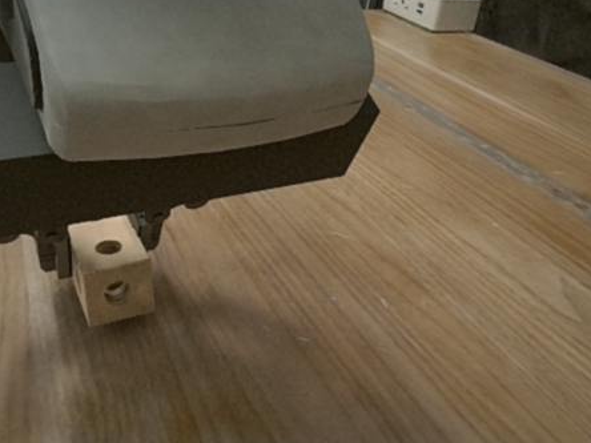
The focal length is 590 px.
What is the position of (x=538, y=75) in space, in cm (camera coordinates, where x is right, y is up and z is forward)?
(28.1, 16.9, 69.6)

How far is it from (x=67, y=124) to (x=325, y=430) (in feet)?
0.570

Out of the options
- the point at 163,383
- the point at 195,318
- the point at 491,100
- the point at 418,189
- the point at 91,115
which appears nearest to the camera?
the point at 91,115

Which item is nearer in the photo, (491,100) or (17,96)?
(17,96)

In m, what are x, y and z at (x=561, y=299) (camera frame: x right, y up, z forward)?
(0.142, -0.042, 0.319)

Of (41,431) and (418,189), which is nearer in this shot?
(41,431)

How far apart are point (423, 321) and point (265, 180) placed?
0.172m

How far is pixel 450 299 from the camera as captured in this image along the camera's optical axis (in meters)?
0.310

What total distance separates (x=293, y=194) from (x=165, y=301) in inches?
5.36

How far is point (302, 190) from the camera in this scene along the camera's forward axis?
1.310 feet

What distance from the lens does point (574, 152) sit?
501mm

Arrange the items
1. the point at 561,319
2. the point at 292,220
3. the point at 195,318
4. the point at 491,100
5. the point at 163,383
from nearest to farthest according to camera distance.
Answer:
the point at 163,383, the point at 195,318, the point at 561,319, the point at 292,220, the point at 491,100

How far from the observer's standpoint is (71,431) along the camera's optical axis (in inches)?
8.52

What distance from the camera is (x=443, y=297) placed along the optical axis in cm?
31.1

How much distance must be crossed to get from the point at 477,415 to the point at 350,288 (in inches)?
3.67

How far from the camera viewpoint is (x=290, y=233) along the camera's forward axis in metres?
0.351

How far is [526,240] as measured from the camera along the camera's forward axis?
370 mm

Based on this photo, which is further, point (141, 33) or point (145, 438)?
point (145, 438)

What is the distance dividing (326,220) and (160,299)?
12.5cm

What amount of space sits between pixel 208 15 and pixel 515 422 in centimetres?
21.1

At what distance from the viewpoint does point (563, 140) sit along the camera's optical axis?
1.716 feet

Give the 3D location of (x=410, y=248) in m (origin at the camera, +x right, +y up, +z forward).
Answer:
(0.068, -0.016, 0.350)

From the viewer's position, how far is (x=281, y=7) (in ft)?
0.361
